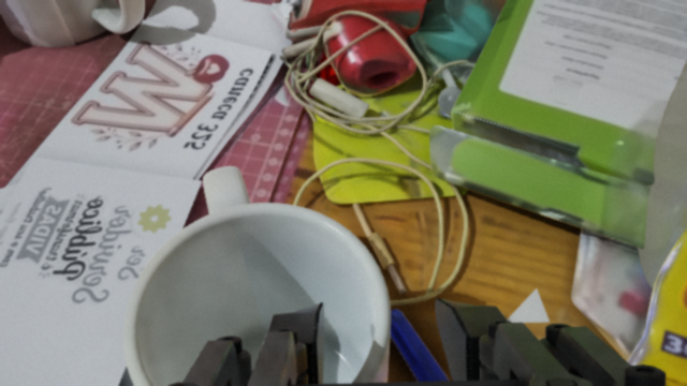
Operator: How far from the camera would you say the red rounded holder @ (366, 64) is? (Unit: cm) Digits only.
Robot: 38.0
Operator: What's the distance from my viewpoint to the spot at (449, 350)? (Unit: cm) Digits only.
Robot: 20.6
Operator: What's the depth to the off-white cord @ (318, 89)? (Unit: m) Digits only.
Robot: 0.385
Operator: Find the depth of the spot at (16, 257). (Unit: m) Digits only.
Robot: 0.336
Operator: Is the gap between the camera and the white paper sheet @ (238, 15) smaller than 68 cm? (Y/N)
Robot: Y
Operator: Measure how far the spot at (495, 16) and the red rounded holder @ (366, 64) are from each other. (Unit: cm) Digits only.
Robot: 8.5
